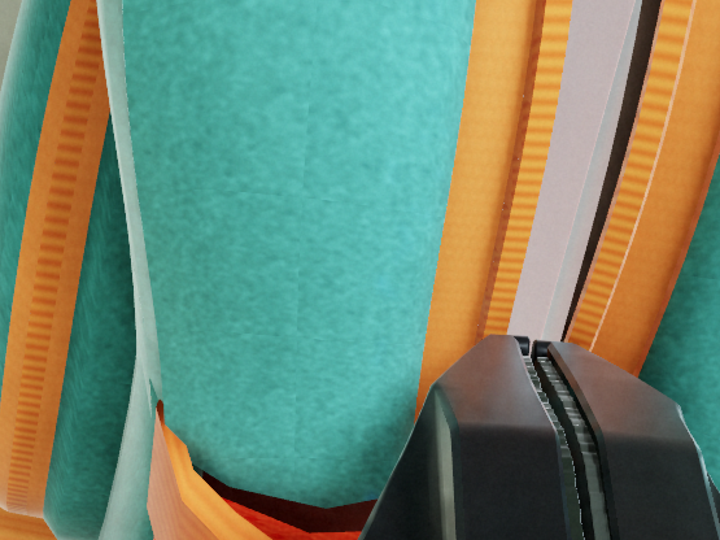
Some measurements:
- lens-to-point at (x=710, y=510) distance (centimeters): 9.2
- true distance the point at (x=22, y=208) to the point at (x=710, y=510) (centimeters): 10.1
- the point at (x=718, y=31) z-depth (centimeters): 10.6
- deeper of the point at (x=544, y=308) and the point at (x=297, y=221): point at (x=544, y=308)
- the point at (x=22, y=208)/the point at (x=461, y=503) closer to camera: point at (x=461, y=503)
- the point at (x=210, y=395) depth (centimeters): 13.5
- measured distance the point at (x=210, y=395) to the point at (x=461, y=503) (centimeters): 4.8
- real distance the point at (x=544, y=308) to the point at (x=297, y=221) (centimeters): 11.2
